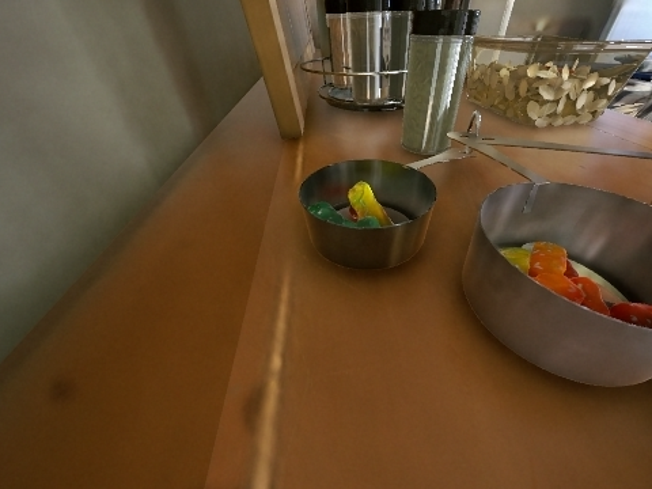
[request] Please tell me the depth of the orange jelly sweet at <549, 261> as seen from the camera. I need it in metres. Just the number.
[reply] 0.085
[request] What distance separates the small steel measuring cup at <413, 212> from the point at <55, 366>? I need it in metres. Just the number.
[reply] 0.154
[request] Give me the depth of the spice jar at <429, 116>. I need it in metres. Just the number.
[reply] 0.184
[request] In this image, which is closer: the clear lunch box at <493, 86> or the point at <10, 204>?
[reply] point at <10, 204>
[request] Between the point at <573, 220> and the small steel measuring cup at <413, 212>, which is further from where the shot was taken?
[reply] small steel measuring cup at <413, 212>
